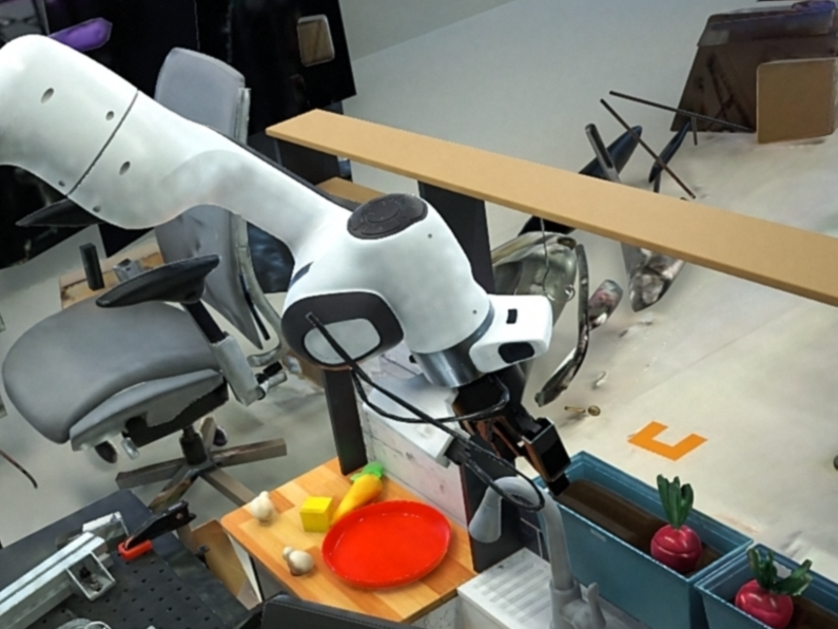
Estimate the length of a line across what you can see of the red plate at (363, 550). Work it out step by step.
Real size ≈ 18.2 cm
Opposite edges: (322, 557), (451, 532)
Size in pixels = √((451 − 322)² + (557 − 532)²) = 131 px
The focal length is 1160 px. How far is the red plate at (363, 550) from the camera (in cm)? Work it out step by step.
Distance = focal length × real size / size in pixels = 1160 × 18.2 / 131 = 161.2 cm
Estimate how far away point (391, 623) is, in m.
0.942
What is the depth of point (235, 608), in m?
1.379
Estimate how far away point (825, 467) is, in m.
2.449
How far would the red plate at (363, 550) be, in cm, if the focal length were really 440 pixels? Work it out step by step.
Distance = focal length × real size / size in pixels = 440 × 18.2 / 131 = 61.1 cm
